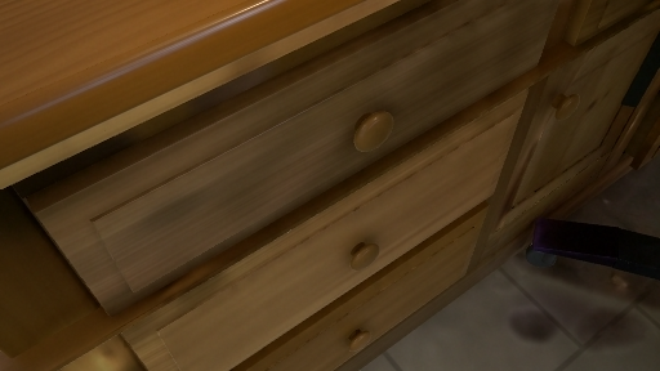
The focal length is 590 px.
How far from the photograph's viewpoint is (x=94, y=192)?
15.39 inches

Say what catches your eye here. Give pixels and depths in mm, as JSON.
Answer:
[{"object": "drawer", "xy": [148, 191], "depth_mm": 415}]

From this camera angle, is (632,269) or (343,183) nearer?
(343,183)

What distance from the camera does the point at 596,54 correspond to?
809mm

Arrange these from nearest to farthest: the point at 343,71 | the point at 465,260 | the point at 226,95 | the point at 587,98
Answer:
1. the point at 226,95
2. the point at 343,71
3. the point at 587,98
4. the point at 465,260

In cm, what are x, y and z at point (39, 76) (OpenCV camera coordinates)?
(-14.5, -5.4, 29.2)

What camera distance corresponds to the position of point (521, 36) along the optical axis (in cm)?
59.8

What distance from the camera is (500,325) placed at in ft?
3.756

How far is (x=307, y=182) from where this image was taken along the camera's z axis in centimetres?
53.2

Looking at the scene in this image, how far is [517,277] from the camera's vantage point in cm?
120.7

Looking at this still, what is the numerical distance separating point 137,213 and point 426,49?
27.4cm

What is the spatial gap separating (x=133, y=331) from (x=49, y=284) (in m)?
0.111

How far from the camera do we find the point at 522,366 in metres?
1.095

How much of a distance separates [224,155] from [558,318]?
93.1 cm

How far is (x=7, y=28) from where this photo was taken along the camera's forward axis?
31.6 centimetres

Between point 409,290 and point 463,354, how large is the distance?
0.918ft

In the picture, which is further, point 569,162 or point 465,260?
point 569,162

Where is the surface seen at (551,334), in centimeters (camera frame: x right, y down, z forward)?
(42.6, 28.7, 113.2)
